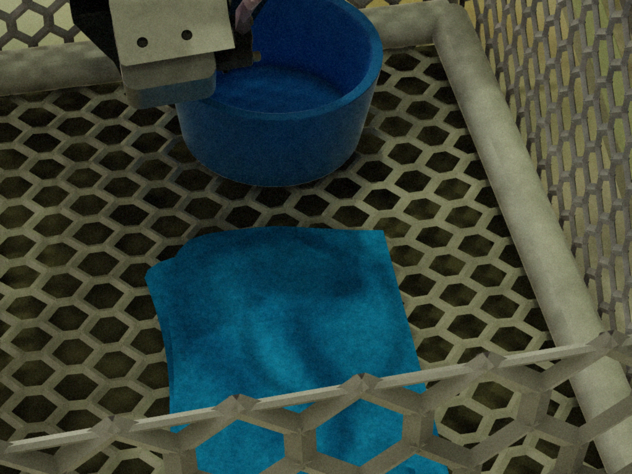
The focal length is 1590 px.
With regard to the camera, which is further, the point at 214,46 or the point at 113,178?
the point at 113,178

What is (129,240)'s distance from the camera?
849 millimetres

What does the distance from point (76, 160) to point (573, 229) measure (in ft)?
0.919

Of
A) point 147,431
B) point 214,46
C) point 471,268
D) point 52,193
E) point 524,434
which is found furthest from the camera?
point 52,193

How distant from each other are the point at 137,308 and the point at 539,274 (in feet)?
0.672

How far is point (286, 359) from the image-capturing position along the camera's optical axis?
2.467ft

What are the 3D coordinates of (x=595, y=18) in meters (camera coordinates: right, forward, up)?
(0.130, 0.743, 0.102)

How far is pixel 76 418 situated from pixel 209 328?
77 millimetres

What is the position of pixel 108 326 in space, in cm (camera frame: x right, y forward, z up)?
(-10.5, 80.6, -4.5)

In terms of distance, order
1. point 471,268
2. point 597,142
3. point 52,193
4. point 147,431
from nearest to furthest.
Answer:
point 147,431, point 597,142, point 471,268, point 52,193

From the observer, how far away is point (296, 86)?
89.4 centimetres

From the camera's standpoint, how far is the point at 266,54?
89.9 cm

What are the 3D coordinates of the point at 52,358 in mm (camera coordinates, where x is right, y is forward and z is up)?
(-125, 754, -58)

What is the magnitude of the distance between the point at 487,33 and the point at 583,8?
0.166 meters

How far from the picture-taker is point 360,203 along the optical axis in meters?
0.837

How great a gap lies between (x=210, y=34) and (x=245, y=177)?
140 millimetres

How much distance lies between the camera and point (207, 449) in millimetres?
716

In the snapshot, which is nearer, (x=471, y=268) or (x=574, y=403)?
(x=574, y=403)

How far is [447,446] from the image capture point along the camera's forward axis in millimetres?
292

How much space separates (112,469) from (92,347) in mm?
73

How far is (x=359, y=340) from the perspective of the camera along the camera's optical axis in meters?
0.765

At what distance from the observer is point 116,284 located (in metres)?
0.790

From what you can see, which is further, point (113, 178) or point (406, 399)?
point (113, 178)
